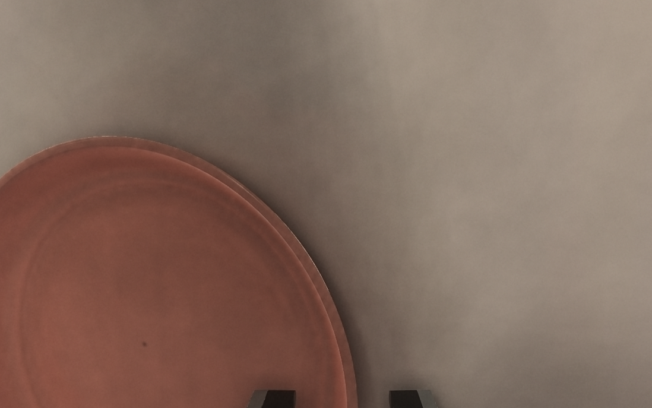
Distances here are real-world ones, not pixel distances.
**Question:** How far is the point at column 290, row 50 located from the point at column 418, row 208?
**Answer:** Looks like 3.3 inches.

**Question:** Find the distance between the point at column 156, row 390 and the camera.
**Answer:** Around 6.3 inches.

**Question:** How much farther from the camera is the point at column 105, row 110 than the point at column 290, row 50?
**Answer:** 1.0 inches, approximately.

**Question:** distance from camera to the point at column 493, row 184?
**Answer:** 4.6 inches or so.

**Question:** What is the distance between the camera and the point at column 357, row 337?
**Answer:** That's 5.4 inches.

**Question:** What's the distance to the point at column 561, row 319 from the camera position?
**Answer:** I'd estimate 4.5 inches.

